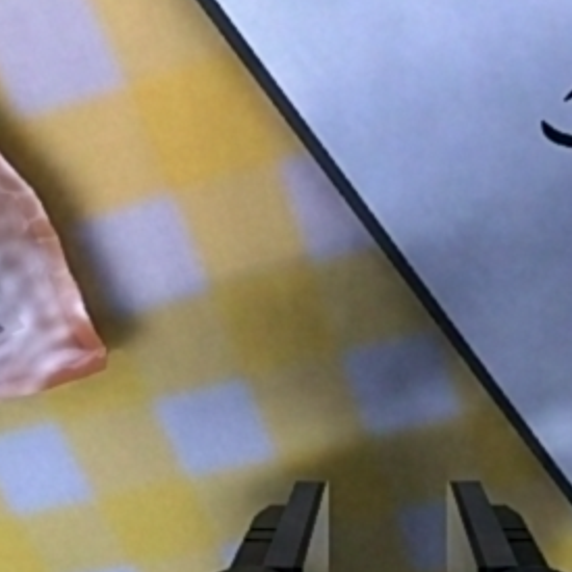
**What is the depth value of point (475, 142)?
A: 40 cm
B: 8 cm
C: 13 cm
D: 23 cm**
C

**the camera and point (254, 100) more than 20 cm apart?
A: Yes
B: No**
B

**Camera-to-point (186, 246) range?
A: 16 cm
B: 10 cm**
A

**Work out how far point (546, 489) is from point (475, 142).
A: 93 cm
B: 11 cm
C: 22 cm
D: 45 cm**
B

**How far is point (427, 552) from me, looking through this camera?
A: 57 cm
B: 19 cm
C: 33 cm**
B

**Work out how far point (546, 489) is from the camera's viewpoint.
A: 18 cm
B: 30 cm
C: 10 cm**
A

